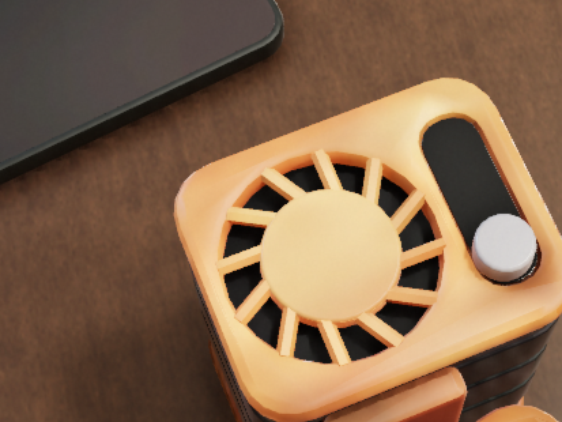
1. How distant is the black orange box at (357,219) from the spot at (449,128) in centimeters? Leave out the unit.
3.0
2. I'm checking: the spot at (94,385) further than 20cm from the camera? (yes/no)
Yes.
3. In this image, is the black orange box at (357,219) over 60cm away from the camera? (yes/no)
No.
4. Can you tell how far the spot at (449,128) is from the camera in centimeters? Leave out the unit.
33.7
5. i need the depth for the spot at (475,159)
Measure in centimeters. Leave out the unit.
33.4
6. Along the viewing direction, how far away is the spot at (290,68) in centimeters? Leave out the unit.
45.6
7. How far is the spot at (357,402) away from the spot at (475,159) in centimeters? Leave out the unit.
5.8
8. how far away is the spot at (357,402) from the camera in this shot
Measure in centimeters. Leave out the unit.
32.6
